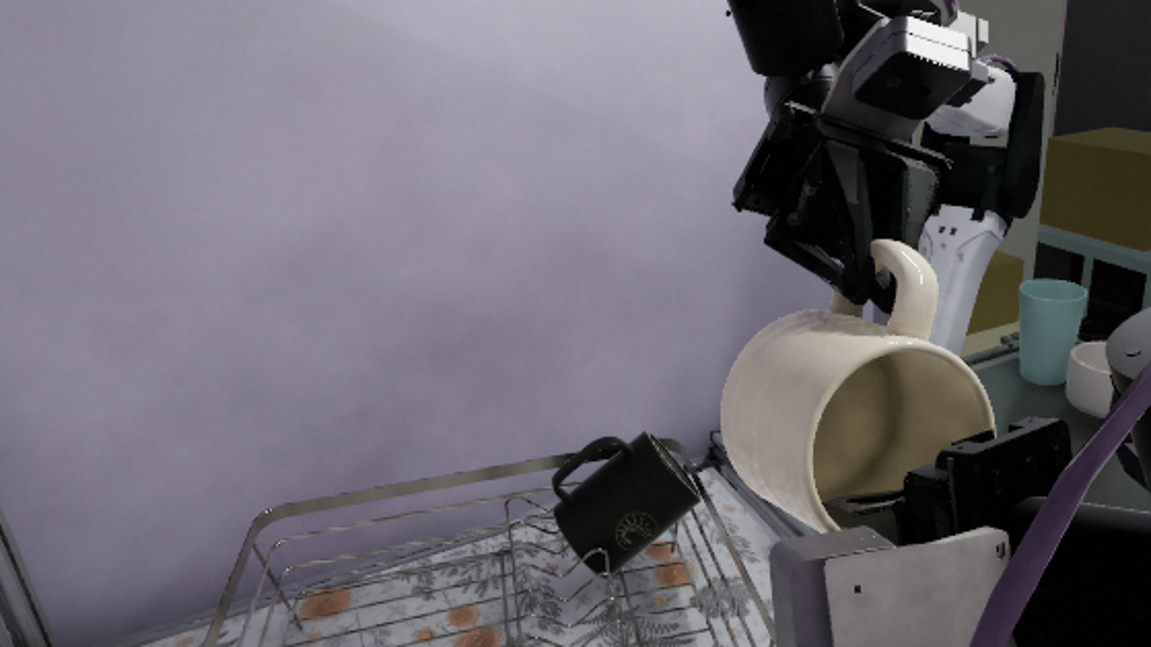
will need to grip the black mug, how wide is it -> 0.123 m
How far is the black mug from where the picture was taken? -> 0.696 m
